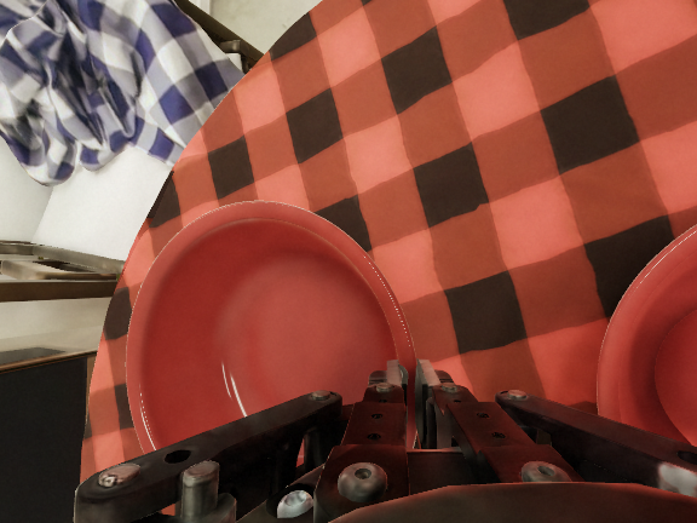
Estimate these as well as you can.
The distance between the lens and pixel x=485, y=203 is 199 mm.
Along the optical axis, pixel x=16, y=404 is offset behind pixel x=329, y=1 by 328 mm.
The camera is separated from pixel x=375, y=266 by 140 mm.
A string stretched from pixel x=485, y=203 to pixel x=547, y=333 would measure 82 mm.
